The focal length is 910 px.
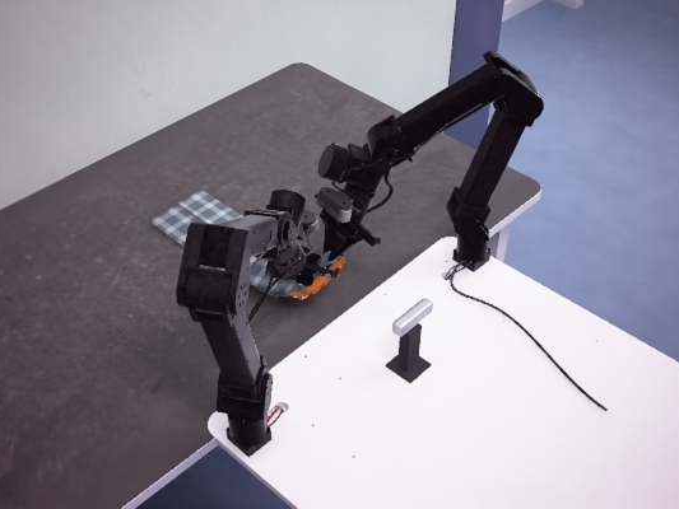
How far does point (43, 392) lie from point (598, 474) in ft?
3.111

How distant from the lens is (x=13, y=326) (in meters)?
1.709

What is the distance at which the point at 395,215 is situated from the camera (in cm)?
195.5

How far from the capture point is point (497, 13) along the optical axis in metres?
3.037

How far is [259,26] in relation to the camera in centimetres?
227.3

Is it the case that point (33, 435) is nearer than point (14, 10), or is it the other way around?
point (33, 435)

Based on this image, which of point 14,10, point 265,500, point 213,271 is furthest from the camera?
point 265,500

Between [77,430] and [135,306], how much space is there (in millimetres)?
300

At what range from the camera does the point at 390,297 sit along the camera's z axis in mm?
1770

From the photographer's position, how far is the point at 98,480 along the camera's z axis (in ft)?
4.787

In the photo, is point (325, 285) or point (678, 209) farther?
point (678, 209)

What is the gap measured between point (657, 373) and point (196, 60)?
1.257 meters

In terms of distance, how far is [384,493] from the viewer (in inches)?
56.86

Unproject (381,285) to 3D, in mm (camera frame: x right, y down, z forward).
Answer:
(83, 61, 1793)

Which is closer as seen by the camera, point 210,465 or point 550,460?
point 550,460

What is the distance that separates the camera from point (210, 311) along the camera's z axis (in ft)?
4.032

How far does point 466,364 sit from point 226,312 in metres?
0.581

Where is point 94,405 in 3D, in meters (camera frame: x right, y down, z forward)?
(-0.424, 0.262, 1.572)

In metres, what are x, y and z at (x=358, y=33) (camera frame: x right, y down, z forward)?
(0.054, -0.623, 2.570)

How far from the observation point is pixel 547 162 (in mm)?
3373

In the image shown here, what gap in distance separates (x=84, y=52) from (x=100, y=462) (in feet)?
2.977

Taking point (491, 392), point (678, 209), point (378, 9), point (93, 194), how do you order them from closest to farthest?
point (491, 392) → point (93, 194) → point (378, 9) → point (678, 209)

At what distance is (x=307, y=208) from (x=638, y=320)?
51.21 inches
